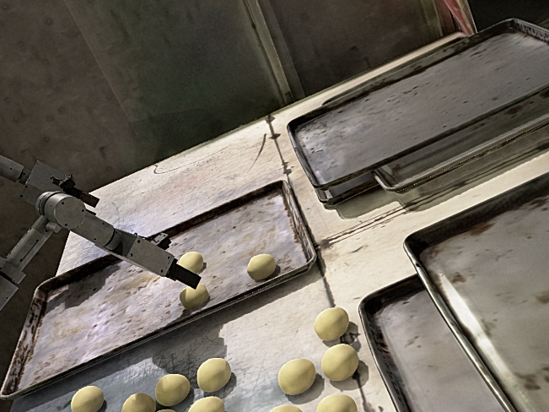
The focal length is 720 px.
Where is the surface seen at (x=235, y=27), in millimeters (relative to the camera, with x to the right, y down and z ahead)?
(-117, -540, 2173)

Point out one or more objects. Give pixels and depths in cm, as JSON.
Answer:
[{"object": "dough ball", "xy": [294, 371], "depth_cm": 106.7}]

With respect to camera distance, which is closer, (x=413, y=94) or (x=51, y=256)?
(x=413, y=94)

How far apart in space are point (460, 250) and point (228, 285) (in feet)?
1.59

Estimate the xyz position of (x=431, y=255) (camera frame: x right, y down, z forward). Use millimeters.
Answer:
(260, 82, 1183)

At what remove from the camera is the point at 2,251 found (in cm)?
239.4

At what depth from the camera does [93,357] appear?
1.35 m

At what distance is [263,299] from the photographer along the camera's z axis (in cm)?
135.2

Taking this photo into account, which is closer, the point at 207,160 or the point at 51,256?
the point at 207,160

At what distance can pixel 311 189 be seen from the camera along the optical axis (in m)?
1.68

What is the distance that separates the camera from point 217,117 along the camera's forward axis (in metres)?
2.29

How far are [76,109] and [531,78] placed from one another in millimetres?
1353

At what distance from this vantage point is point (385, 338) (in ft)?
3.58

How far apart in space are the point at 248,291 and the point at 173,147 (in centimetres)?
107.0

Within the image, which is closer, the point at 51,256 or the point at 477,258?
the point at 477,258

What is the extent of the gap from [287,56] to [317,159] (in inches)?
26.58

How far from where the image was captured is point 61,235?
239.6cm

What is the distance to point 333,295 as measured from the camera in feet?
4.15
